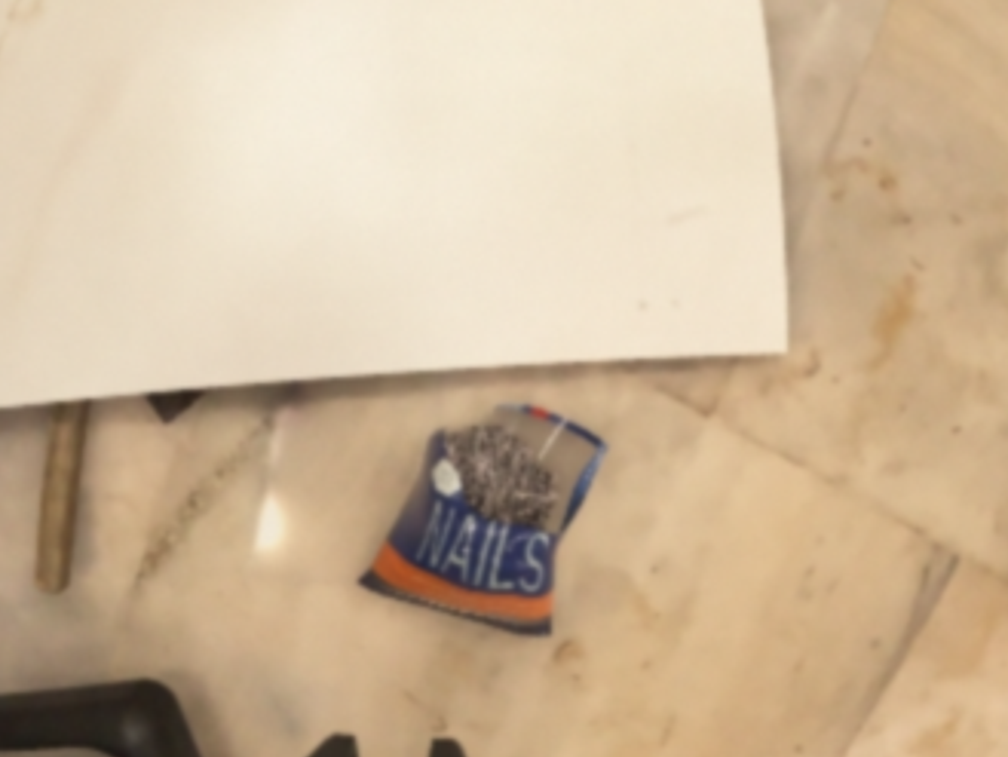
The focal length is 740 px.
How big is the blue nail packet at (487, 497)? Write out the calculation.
Physical size: about 14.4 cm
Opposite edges: (452, 615), (516, 404)
Size in pixels = sqrt((516 - 452)^2 + (615 - 404)^2) = 220 px
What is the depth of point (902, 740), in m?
0.543
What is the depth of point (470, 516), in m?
0.424
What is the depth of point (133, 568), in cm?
48.6
